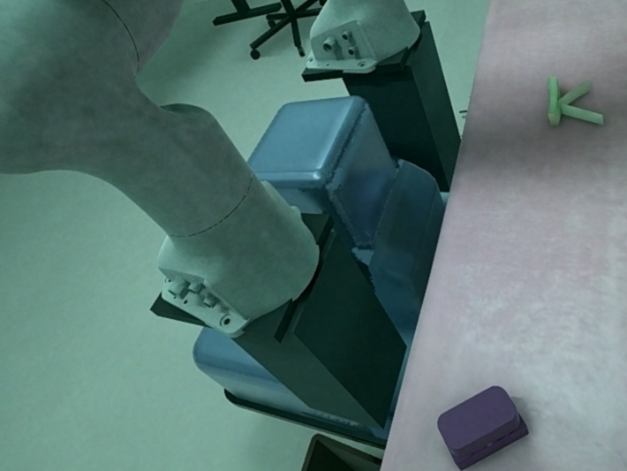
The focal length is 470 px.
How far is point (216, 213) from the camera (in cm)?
45.0
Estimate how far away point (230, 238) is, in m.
0.471
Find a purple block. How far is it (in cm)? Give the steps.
Pixel: (490, 414)
Edges: (446, 445), (515, 407)
Size in the image = sqrt((515 - 446)^2 + (445 - 407)^2) = 79 px
True size: about 5.9 cm
Depth = focal length * true size / size in the image = 470 * 5.9 / 79 = 35.1 cm
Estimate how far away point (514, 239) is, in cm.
49.6
